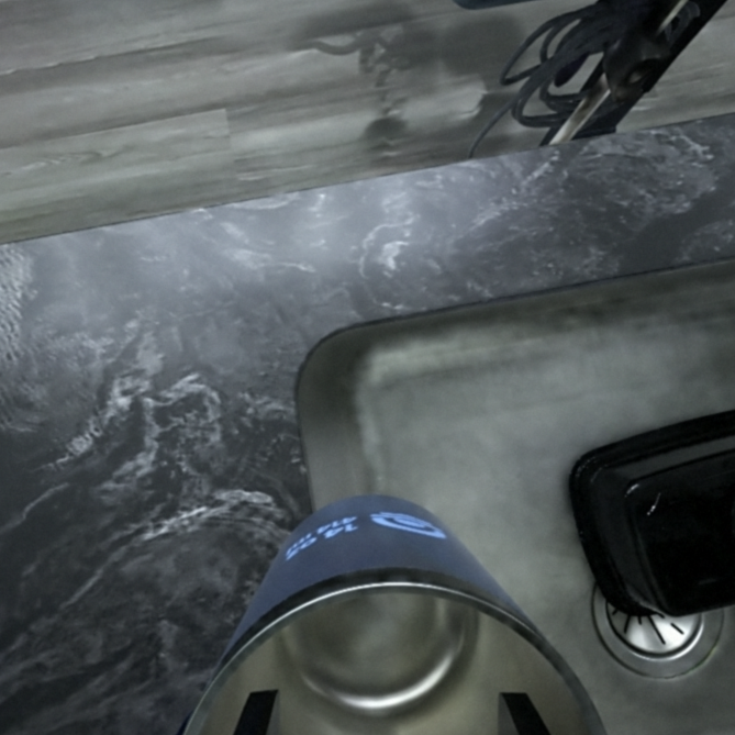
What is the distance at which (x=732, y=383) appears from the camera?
377mm

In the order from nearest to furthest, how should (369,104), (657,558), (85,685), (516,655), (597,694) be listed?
(516,655) → (85,685) → (657,558) → (597,694) → (369,104)

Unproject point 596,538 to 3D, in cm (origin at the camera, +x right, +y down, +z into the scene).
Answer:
(20.2, 15.2, 35.4)

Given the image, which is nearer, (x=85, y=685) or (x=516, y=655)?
(x=516, y=655)

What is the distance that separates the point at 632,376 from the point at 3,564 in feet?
1.599

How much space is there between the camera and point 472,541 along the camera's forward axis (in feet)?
1.179

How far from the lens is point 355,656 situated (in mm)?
154

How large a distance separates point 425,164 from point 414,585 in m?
1.270

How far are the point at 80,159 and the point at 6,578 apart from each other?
1.354 m

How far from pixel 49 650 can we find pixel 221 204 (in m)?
0.270

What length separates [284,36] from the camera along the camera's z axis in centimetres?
122.0

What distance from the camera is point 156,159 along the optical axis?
1.178 metres

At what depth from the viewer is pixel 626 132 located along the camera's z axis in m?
0.248

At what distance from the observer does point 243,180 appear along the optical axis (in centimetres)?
117.1

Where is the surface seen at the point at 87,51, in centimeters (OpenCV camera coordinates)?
(-83.1, -93.5, 121.5)

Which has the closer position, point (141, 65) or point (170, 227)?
point (170, 227)

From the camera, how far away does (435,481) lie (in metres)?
0.365
